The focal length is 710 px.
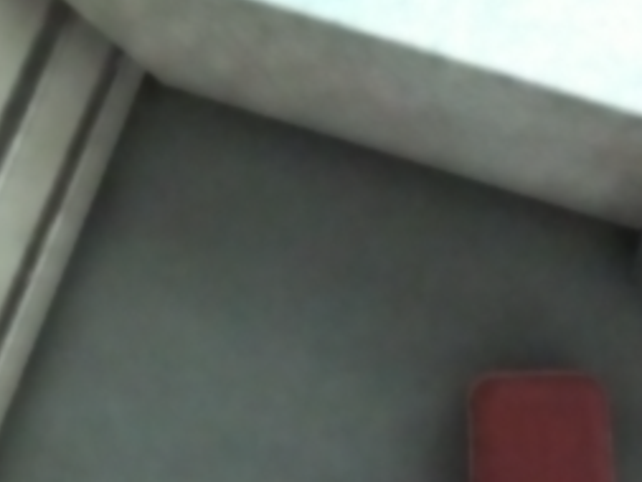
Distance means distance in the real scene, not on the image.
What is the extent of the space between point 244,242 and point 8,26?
0.208ft

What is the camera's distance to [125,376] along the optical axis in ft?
0.561

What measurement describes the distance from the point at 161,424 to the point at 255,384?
22 mm

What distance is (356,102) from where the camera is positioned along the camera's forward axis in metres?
0.132

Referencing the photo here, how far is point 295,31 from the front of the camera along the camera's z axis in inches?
4.18

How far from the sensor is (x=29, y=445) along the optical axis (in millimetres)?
173

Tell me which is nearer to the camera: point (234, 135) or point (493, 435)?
point (493, 435)

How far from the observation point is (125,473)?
16.8 centimetres

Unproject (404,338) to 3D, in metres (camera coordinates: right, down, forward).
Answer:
(0.020, 0.022, 0.160)

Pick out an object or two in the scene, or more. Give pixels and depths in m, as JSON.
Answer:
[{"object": "red box", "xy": [551, 445], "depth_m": 0.123}]

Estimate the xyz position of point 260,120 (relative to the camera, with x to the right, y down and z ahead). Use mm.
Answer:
(-13, -29, 173)

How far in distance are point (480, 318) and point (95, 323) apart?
0.285ft

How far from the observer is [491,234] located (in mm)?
159

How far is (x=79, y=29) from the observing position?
15.0cm

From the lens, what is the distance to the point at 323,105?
143 millimetres

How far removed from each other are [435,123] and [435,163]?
0.033 meters

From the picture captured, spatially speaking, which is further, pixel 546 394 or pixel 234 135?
pixel 234 135
